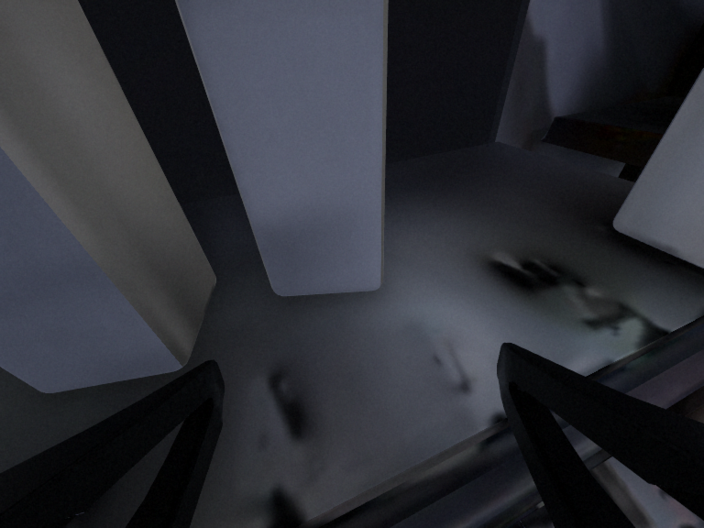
Question: need to line the fingers up with the tall box near x=324, y=74, which way, left or right?
Answer: left

Question: How would the gripper need to translate, in its own coordinates, for its tips to touch the spot at x=38, y=49? (in centimeters)
Answer: 9.3cm to the left / 9.6cm up / 2.9cm forward

Question: how much sideways and how much vertical for the gripper to target the spot at x=26, y=86
(in centimeters)
Answer: 9.0cm to the left / 8.5cm up

Question: How far to go forward till I'm level with the tall box near x=324, y=74? (in centimeters)
Answer: 4.5cm

Question: Lateral shift needed to align the end effector with the spot at x=257, y=59? (in centimeters)
Answer: 3.4cm to the left

Question: Can you tell how far the spot at x=257, y=59 is from the camera? (in centimeters)
Answer: 9.4cm

Question: Is it an upward or downward move in the gripper's image to point at the tall box near x=324, y=74?
Answer: up

